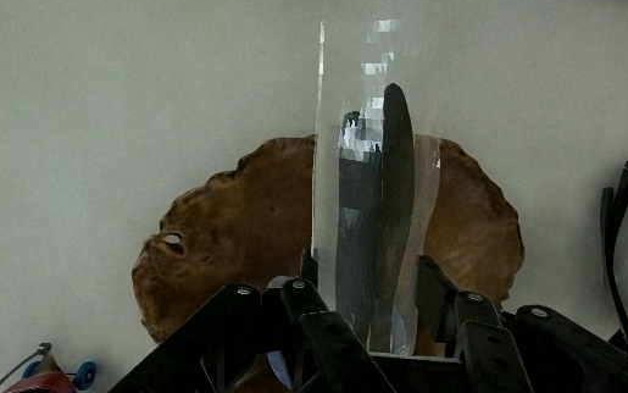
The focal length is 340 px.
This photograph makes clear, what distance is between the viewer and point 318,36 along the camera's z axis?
21.7 cm

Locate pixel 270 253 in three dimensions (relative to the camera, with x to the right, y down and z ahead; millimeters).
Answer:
(-30, 39, 228)

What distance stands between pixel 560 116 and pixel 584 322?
0.167 m

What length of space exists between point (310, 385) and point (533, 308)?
0.273 ft

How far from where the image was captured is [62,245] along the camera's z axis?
24.6cm

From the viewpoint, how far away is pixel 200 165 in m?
0.234

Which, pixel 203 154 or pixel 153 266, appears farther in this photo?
pixel 203 154

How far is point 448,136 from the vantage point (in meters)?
0.234

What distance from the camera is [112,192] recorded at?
23.7 cm

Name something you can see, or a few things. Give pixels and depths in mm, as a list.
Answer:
- wrapped cutlery packet (382, 148): 121 mm

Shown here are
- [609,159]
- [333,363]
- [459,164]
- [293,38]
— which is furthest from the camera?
[609,159]

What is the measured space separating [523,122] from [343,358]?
0.734 ft

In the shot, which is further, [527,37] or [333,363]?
[527,37]

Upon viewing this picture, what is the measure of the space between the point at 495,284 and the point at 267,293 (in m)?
0.158

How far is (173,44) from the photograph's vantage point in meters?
0.215

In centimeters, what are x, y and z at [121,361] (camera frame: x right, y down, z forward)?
(-16.2, 13.9, 27.2)

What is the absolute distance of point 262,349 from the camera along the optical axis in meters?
0.111

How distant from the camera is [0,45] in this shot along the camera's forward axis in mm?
212
